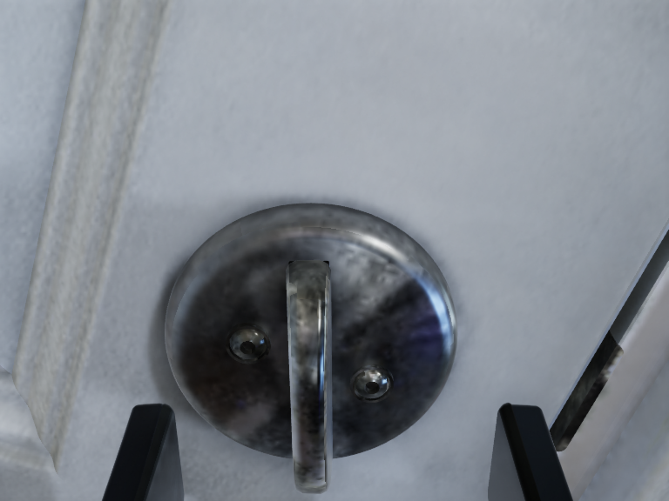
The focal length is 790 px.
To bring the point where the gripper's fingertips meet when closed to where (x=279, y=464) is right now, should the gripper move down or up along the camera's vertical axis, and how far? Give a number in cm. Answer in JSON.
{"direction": "down", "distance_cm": 2.0}

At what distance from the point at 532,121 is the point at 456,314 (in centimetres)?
4.5

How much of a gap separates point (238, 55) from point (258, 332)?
0.179ft

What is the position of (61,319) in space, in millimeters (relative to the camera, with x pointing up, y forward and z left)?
(-15, 176, 61)

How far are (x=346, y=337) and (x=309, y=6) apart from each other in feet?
0.212

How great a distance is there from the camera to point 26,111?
0.158m

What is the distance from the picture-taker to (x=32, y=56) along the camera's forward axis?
0.501 feet

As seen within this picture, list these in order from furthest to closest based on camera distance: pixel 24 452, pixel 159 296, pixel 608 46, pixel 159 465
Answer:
pixel 24 452 → pixel 159 296 → pixel 608 46 → pixel 159 465

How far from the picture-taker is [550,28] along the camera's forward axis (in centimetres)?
14.3

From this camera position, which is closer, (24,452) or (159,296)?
(159,296)

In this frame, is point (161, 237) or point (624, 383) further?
point (624, 383)

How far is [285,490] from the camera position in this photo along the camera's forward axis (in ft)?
0.634

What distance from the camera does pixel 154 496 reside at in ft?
0.392

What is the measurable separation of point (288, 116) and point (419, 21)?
0.098 feet

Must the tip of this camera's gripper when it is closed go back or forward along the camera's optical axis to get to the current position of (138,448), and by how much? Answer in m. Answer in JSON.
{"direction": "back", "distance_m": 0.019}

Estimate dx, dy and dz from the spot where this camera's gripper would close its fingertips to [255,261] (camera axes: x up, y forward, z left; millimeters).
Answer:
(30, 12, 15)

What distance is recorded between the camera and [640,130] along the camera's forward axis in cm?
15.2

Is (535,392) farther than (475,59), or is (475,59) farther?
(535,392)

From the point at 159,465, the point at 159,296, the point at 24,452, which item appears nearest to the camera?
the point at 159,465

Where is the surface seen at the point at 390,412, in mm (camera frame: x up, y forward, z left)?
(-35, 171, -12)

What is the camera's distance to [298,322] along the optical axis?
0.140 m

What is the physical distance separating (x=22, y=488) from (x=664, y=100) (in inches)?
6.66

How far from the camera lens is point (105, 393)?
18.0cm

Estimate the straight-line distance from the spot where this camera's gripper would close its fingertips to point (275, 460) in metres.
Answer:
0.052

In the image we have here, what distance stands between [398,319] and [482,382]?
0.032 metres

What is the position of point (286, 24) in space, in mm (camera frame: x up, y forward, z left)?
(41, 143, 9)

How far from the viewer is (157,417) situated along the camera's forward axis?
130mm
